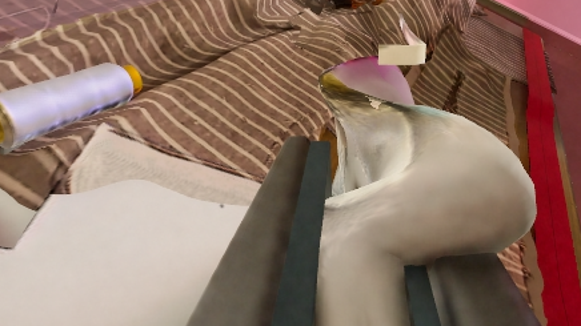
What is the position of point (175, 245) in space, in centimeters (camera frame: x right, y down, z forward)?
(-4.0, 2.9, 18.4)

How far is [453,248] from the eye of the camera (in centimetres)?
4.1

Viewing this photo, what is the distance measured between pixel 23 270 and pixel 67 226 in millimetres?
20

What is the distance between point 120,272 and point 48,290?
0.02 meters

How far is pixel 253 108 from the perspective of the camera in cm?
24.8

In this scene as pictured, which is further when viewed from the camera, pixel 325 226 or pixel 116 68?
pixel 116 68

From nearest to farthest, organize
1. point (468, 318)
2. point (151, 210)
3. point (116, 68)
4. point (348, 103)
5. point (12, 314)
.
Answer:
point (468, 318) < point (348, 103) < point (12, 314) < point (151, 210) < point (116, 68)

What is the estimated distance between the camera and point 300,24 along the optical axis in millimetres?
331

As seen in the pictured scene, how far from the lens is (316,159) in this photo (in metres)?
0.07

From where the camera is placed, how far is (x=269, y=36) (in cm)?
30.3

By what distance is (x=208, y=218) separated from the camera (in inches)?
7.77

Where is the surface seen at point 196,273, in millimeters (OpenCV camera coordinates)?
(-31, 38, 178)

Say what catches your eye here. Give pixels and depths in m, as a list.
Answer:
- white thread spool (88,88): 0.208 m
- crumpled white scrap (420,157): 0.044 m

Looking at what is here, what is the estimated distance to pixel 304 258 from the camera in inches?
1.77

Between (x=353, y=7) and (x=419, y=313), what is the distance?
38.4cm

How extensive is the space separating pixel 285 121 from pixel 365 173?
17.5cm

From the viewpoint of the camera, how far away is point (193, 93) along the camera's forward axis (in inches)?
9.44

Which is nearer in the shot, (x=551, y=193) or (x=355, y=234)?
(x=355, y=234)
